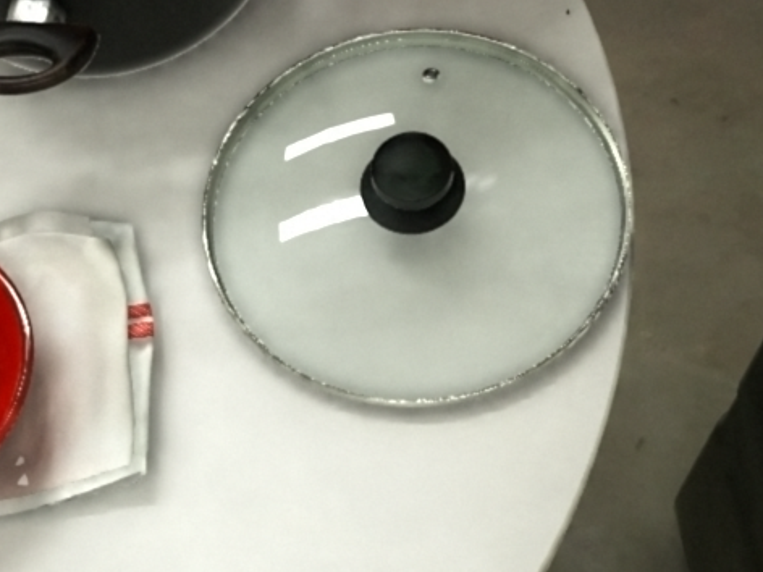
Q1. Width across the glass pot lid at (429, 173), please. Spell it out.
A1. twenty-five centimetres

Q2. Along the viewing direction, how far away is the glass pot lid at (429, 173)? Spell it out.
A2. seventy-two centimetres

